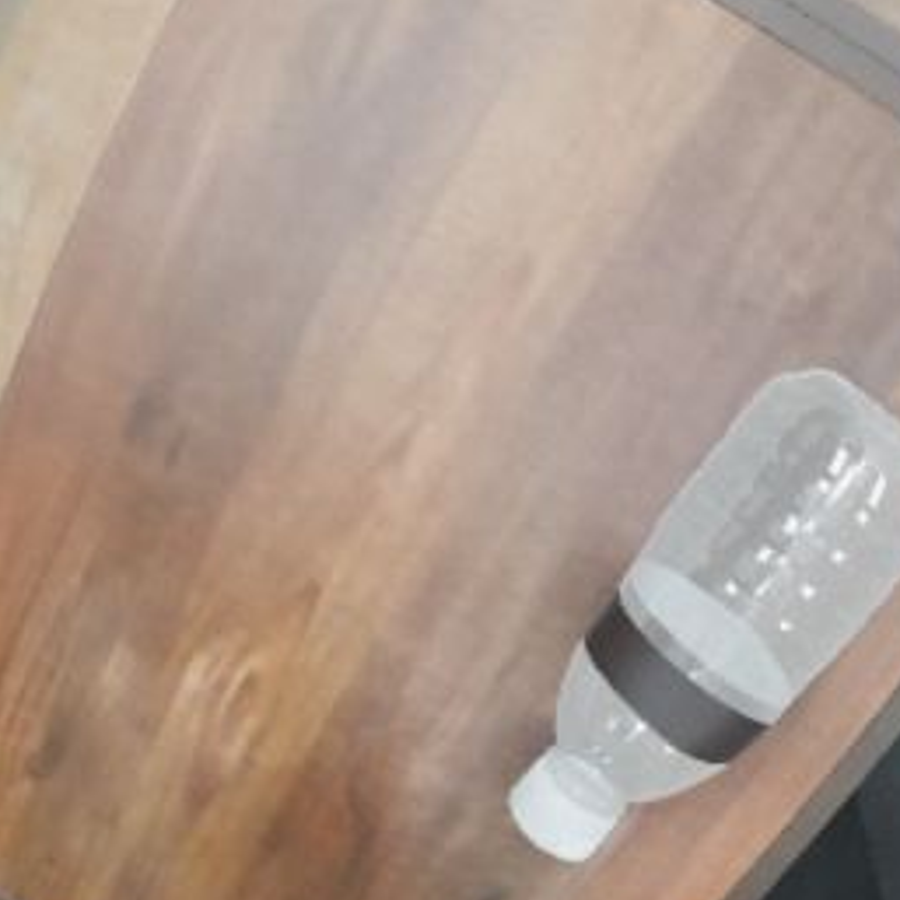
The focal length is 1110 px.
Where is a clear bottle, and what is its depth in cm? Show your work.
Location: (670, 663)
Edges: (648, 539), (814, 675)
Size in the image = √((814 - 648)² + (675 - 539)²) = 215 px
Real size ≈ 6.0 cm
Depth = focal length · real size / size in the image = 1110 · 6.0 / 215 = 31.0 cm
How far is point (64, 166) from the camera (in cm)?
33.1
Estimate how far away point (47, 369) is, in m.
0.359
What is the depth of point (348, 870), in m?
0.406
